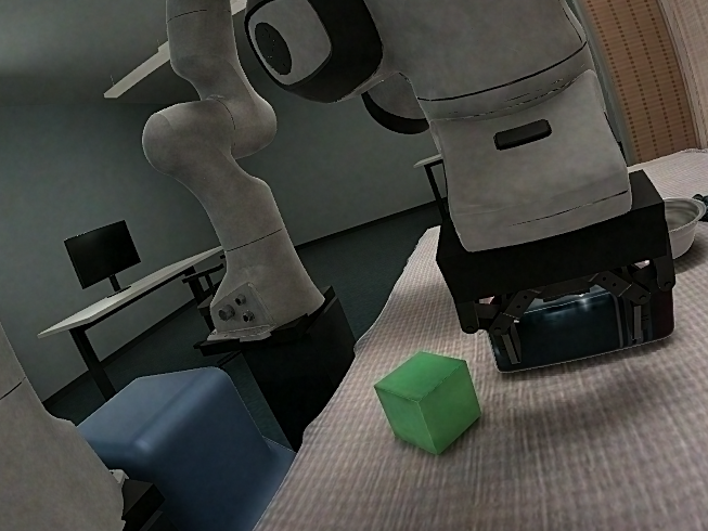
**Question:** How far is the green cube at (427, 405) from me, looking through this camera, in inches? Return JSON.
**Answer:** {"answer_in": 10.3}

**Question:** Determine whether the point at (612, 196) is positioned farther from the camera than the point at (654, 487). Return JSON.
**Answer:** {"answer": false}

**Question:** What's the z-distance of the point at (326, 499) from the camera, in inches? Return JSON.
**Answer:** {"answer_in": 10.4}

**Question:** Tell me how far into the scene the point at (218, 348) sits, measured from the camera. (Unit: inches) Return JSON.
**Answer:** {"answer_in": 26.2}

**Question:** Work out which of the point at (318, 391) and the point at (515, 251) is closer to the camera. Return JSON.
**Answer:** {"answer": "point at (515, 251)"}

